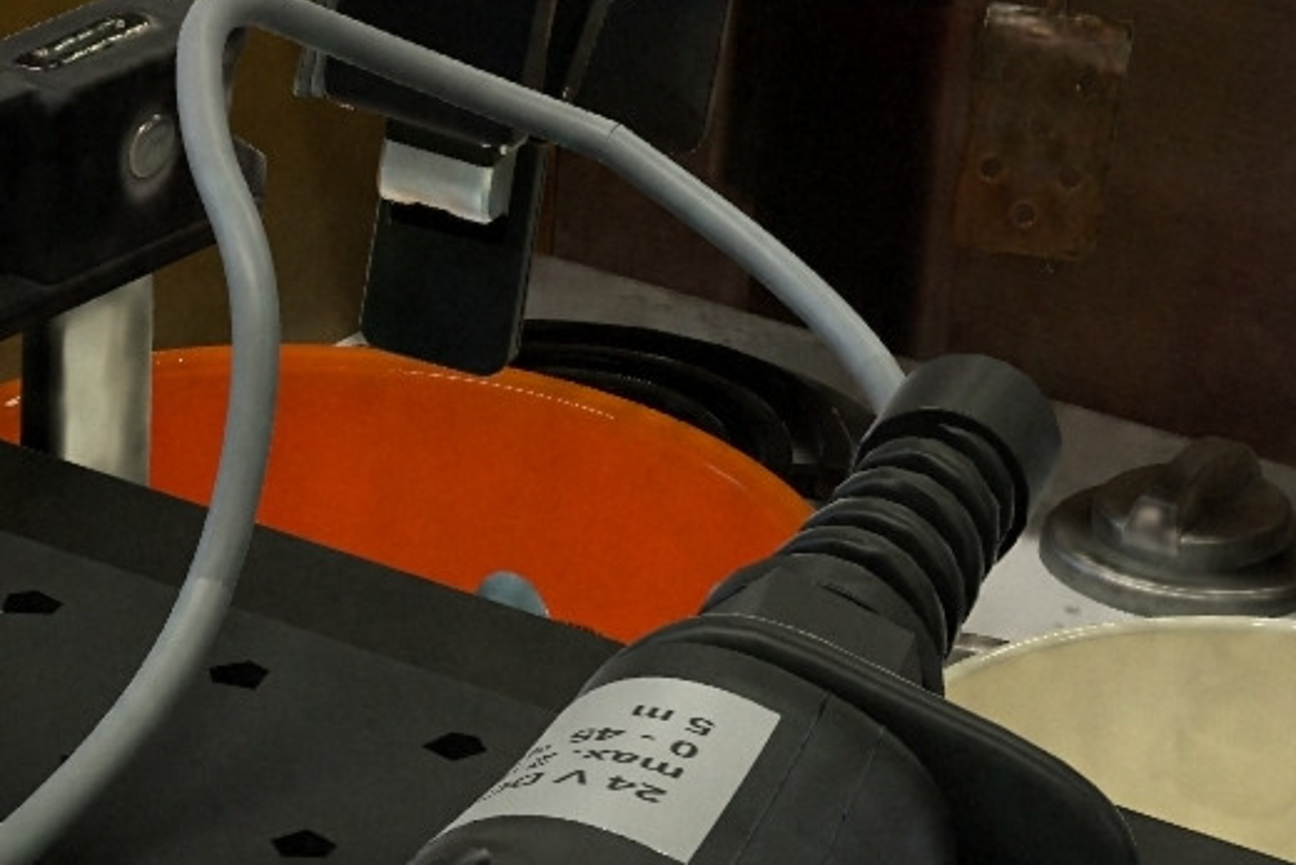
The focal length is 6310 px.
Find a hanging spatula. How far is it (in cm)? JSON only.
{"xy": [1000, 130], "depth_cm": 114.2}
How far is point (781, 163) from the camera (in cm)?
124.5
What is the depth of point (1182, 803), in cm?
96.2
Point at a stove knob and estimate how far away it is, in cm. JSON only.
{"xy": [1182, 499], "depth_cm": 114.5}
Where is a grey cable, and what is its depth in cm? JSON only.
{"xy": [225, 195], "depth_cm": 60.7}
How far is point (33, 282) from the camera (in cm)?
67.8
